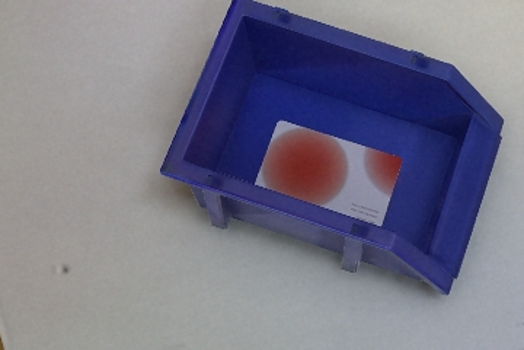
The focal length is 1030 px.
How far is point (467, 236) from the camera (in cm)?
63.3
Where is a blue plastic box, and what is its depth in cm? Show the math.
Pixel: (443, 185)
Opposite edges: (190, 97), (483, 195)
Size in the image = sqrt((483 - 190)^2 + (195 - 97)^2) = 309 px
Real size: about 18.8 cm
Depth = focal length * real size / size in the image = 1030 * 18.8 / 309 = 62.7 cm
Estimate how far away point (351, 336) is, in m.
0.64
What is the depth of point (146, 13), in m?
0.70
